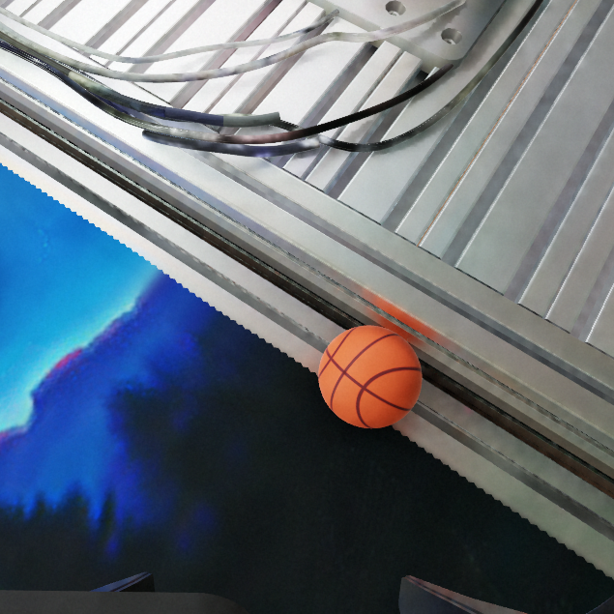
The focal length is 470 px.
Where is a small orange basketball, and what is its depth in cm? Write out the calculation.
Position in the image: (377, 388)
Opposite edges: (318, 377), (421, 377)
Apparent size = 421 − 318 = 103 px
Real size ≈ 6.0 cm
Distance from the camera = focal length × real size / apparent size = 470 × 6.0 / 103 = 27.4 cm
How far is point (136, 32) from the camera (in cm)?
33.2
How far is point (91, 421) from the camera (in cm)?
31.5
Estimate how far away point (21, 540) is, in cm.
29.2
